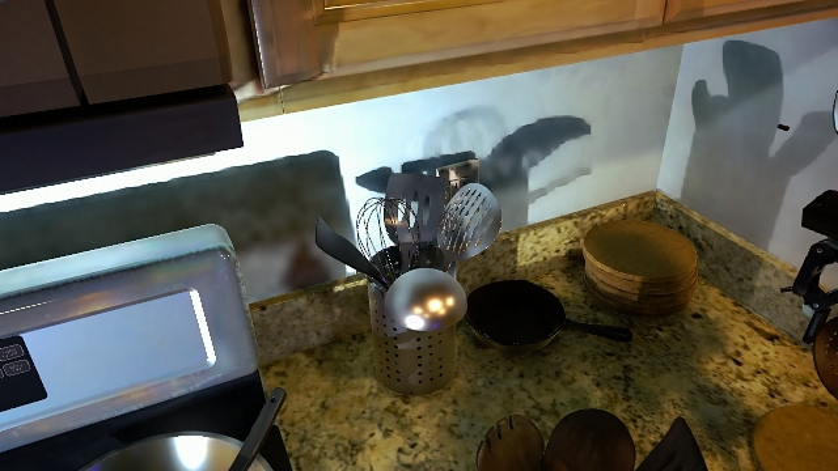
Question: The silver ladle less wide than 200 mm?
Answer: yes

